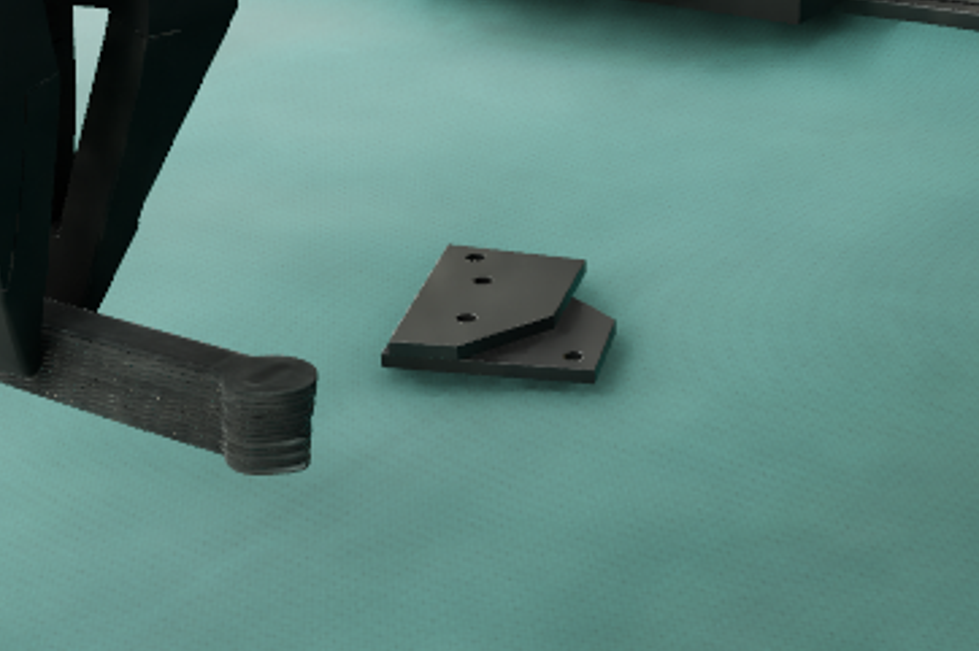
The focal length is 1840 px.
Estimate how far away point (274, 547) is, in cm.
39.3
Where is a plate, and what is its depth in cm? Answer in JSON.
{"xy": [520, 290], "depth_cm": 47.2}
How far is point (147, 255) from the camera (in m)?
0.545
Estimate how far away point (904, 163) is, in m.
0.552
